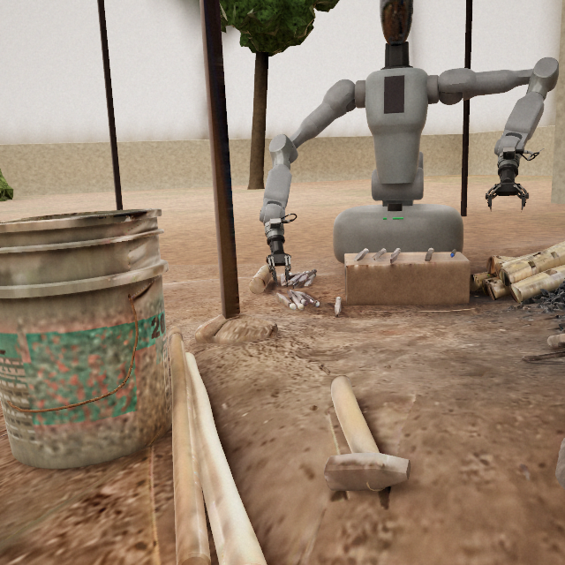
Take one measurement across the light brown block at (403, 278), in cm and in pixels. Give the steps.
True span ~ 40.4 cm
Edges: (345, 279), (469, 278)
Apparent span = sqrt((469 - 345)**2 + (279 - 278)**2) = 124 px
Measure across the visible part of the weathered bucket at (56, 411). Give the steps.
True span ~ 39.8 cm
Edges: (81, 212), (87, 465)
Apparent span = sqrt((87 - 81)**2 + (465 - 212)**2) = 253 px
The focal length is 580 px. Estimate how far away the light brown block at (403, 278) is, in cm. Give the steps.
Depth = focal length * true span / apparent span = 580 * 40.4 / 124 = 189.0 cm
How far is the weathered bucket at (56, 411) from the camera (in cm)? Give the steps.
Depth = focal length * true span / apparent span = 580 * 39.8 / 253 = 91.2 cm
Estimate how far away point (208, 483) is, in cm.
77.6
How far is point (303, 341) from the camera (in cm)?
148.7
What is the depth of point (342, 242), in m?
2.437
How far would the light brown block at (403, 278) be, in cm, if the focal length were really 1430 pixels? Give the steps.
Depth = focal length * true span / apparent span = 1430 * 40.4 / 124 = 465.9 cm
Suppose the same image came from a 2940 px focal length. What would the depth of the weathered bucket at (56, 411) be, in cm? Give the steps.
Depth = focal length * true span / apparent span = 2940 * 39.8 / 253 = 462.5 cm
